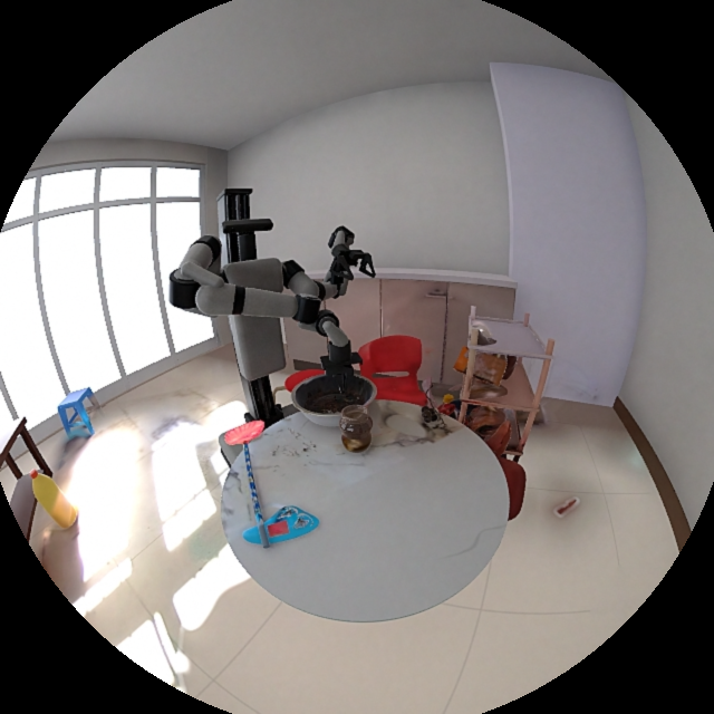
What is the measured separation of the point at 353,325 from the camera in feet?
5.75

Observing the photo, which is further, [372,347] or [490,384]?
[372,347]

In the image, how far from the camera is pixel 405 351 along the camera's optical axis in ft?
4.50

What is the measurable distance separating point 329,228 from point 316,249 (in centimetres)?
24.8

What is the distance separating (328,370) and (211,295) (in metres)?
0.32

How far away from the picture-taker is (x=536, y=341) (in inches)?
30.21

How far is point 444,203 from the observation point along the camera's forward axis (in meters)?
1.69

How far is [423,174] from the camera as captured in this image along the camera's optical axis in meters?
1.66

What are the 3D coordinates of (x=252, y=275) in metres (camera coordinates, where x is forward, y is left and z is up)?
(0.740, 0.325, 0.256)

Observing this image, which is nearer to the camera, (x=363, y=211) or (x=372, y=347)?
(x=372, y=347)

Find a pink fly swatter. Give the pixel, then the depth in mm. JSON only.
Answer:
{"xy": [243, 433], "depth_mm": 743}

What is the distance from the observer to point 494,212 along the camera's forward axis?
155.1 centimetres

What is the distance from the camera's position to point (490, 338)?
81.1 cm

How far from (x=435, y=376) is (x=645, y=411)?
1.51 m

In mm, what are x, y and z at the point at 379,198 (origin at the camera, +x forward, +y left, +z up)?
(1884, -190, 1322)

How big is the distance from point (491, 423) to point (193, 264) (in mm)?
988

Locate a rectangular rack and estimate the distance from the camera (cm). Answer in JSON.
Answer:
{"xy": [515, 341], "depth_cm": 77.3}

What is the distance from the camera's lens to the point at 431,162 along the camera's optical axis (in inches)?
62.63

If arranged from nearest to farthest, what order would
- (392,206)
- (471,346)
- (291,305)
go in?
(291,305) → (471,346) → (392,206)
